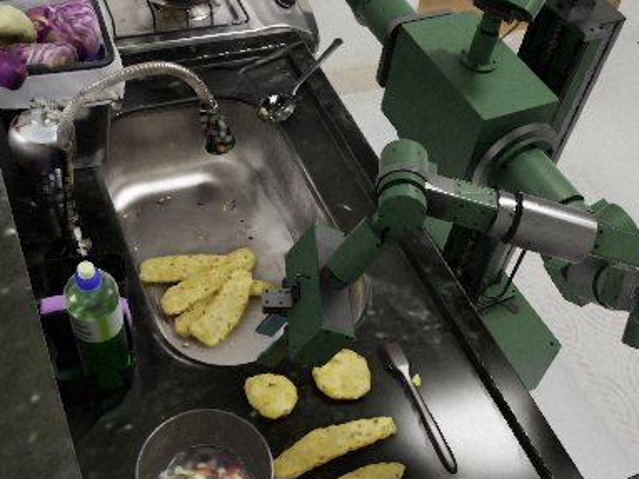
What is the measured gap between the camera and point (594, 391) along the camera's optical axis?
7.386 feet

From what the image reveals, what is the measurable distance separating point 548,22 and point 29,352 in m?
1.135

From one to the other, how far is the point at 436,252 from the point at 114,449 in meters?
0.547

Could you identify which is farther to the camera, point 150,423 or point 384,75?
point 384,75

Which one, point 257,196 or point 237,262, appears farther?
point 257,196

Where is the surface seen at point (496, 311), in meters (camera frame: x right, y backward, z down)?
(0.436, -2.075, 0.177)

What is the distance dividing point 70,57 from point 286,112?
1.375ft

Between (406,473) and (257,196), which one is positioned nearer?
(406,473)

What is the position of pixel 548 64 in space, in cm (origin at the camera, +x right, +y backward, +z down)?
(42.7, -157.4, -32.7)

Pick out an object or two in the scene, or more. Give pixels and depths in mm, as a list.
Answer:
- yellow speckled peel (216, 314): 1370 mm
- flexible tap (214, 119): 1087 mm

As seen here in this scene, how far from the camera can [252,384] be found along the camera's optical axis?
43.29 inches

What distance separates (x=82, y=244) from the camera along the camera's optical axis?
3.813 ft

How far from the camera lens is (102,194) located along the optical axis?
1.295 m

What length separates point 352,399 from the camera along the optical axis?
111.4cm

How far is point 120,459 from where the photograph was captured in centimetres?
102.4

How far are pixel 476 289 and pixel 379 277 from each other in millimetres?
801

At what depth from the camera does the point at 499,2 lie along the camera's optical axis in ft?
4.348

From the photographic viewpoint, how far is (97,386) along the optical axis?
1.066 meters
